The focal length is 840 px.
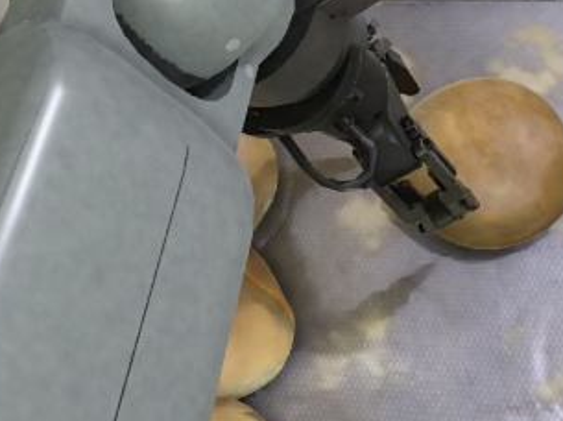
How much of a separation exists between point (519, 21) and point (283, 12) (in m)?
0.372

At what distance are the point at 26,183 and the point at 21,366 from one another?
4.6 cm

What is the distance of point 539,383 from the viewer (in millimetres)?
545

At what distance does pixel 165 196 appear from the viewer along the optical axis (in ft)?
0.798

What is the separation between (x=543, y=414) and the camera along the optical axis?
538 mm

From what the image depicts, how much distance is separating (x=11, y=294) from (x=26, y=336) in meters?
0.011

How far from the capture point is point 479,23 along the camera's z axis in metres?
0.642

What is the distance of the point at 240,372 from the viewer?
0.543m

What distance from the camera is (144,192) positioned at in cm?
23.7

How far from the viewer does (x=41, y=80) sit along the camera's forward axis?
0.731ft

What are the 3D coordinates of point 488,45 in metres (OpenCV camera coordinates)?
(0.152, -0.123, 0.634)

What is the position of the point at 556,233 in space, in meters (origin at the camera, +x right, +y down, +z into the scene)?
(0.181, 0.015, 0.577)

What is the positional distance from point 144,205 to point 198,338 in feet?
0.141

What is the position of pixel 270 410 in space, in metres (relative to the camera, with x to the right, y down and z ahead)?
(-0.008, 0.131, 0.561)

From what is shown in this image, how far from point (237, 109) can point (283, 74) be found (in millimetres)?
48

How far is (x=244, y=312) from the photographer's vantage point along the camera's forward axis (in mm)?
540

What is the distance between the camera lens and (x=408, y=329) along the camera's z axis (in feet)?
1.863
